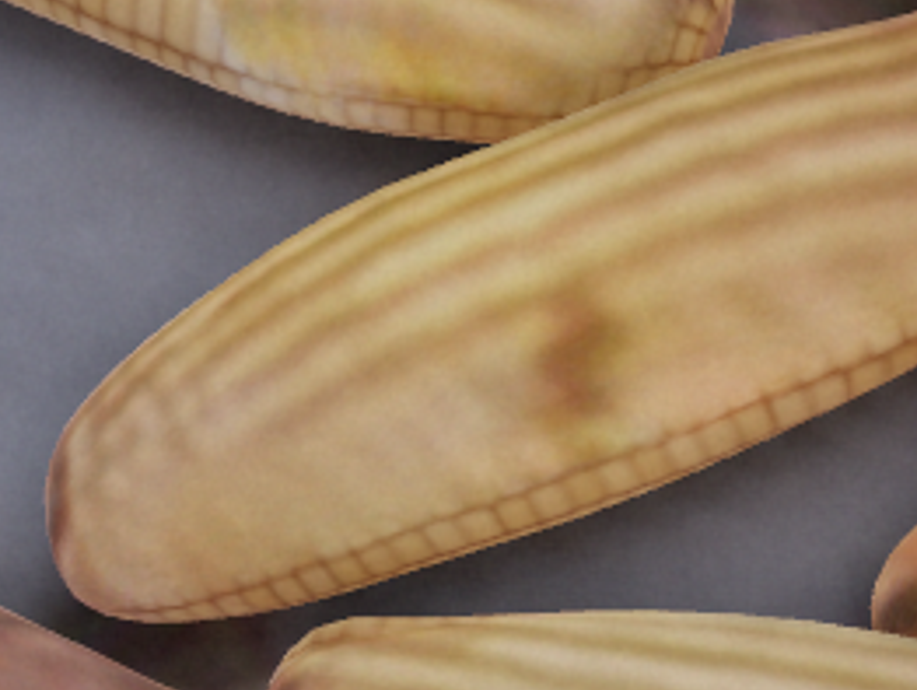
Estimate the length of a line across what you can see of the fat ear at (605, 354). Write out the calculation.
Actual span ≈ 5.4 cm
Endpoints: (520, 136), (657, 486)
Span in the image = sqrt((657 - 520)^2 + (486 - 136)^2) = 376 px
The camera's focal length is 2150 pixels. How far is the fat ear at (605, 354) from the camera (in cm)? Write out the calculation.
Distance from the camera = focal length * actual span / span in the image = 2150 * 5.4 / 376 = 30.9 cm
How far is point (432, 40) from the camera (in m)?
0.32
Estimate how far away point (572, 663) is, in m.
0.29
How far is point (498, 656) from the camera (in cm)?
29.3
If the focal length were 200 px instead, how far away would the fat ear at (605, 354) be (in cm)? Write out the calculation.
Distance from the camera = focal length * actual span / span in the image = 200 * 5.4 / 376 = 2.9 cm
